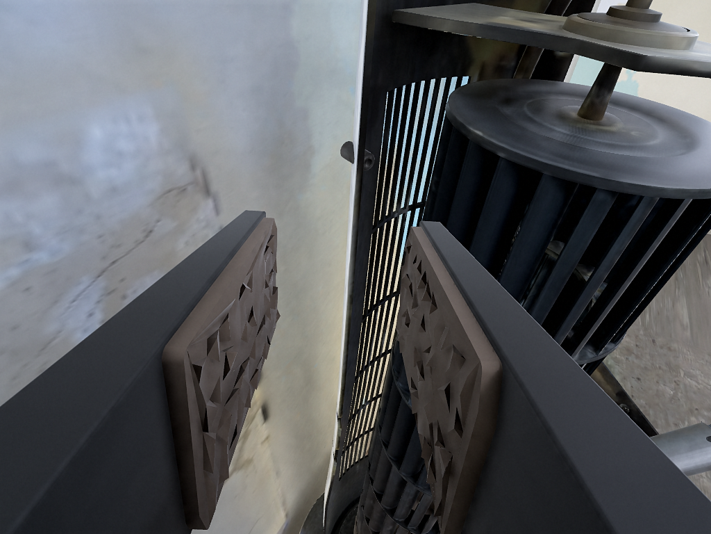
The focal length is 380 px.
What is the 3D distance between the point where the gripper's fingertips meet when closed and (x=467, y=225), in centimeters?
6.5

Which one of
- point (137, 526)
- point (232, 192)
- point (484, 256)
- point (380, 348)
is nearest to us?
point (137, 526)

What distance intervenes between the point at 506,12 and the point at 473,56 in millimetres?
37

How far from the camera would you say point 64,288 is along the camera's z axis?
16.9cm

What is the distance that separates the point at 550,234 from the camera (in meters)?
0.11

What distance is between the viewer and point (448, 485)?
0.04 meters

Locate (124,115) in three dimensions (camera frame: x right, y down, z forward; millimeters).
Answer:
(-99, -65, 163)

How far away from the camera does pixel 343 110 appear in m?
0.31

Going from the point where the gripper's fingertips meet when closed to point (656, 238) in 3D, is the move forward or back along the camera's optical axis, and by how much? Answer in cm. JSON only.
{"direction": "forward", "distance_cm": 2.1}

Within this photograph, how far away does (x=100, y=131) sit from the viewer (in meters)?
0.16

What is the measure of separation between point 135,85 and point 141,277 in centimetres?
9.3

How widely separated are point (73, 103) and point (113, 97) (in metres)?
0.02

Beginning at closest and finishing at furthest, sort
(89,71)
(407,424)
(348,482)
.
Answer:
(89,71), (407,424), (348,482)

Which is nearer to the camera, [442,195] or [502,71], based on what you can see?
[442,195]

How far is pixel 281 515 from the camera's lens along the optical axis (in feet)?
1.85

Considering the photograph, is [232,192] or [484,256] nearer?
[484,256]

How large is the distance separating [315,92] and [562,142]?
20.5cm

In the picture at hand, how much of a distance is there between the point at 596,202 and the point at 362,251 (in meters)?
0.12

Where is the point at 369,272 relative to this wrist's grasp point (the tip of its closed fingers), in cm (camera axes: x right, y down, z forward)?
(1.1, 0.1, 14.7)

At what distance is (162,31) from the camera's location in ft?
0.54

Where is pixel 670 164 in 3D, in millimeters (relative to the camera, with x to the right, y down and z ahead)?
(82, -27, 99)

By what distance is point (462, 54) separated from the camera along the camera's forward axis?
0.18m

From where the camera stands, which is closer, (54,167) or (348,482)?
(54,167)

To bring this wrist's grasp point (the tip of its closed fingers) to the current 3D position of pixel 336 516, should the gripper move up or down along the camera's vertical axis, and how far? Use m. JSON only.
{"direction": "down", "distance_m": 0.333}

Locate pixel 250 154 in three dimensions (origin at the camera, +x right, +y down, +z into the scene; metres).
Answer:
(-0.065, -0.070, 0.237)

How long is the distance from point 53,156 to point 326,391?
0.45m

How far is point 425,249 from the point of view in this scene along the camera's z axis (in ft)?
0.21
